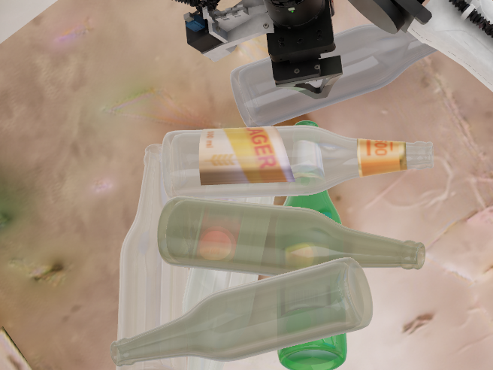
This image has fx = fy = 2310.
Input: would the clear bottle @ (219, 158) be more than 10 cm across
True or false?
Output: False
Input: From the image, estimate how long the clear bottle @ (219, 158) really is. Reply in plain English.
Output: Measured along its longest side, the clear bottle @ (219, 158) is about 28 cm.
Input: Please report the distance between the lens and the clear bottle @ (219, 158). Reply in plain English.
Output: As far as I can tell, the clear bottle @ (219, 158) is 234 cm from the camera.
